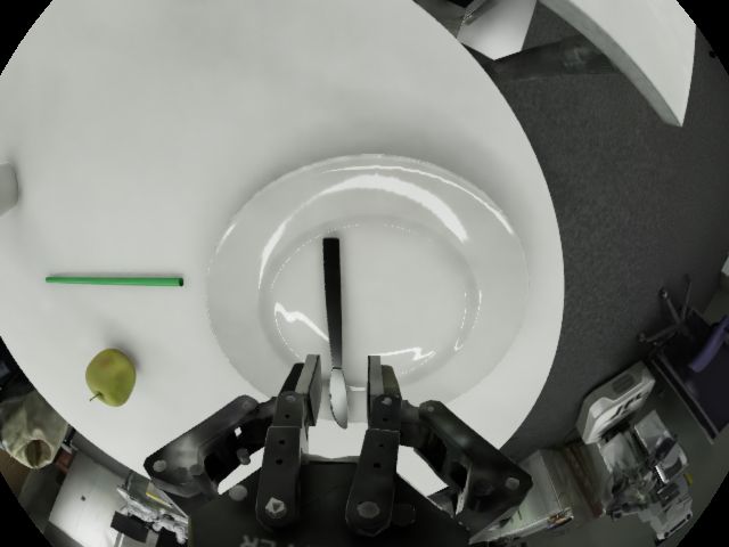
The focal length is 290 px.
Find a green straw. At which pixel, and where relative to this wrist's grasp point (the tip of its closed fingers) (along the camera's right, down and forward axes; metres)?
(180,280), offset (-0.151, -0.048, 0.058)

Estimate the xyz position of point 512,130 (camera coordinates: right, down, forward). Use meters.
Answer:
(0.104, -0.101, 0.166)

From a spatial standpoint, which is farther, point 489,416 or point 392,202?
point 489,416

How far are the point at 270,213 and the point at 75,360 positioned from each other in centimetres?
46.9

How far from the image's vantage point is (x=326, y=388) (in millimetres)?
258

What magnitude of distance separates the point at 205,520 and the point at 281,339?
18.8 cm

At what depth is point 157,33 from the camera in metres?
0.115

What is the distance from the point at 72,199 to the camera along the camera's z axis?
6.60 inches

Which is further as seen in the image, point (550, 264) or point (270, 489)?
point (550, 264)

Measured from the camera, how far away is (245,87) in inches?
5.82

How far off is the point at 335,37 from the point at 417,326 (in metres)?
0.222

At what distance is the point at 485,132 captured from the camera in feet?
0.550

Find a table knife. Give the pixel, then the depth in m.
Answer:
(332,288), 0.202 m

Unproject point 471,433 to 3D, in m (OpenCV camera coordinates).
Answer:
(0.039, 0.059, 0.089)

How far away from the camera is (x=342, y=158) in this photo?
147 millimetres

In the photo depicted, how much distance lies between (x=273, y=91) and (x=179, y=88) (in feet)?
0.242

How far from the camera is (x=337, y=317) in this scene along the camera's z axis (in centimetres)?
21.2

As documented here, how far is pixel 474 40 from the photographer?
1.388 feet

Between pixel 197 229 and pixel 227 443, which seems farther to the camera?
pixel 197 229
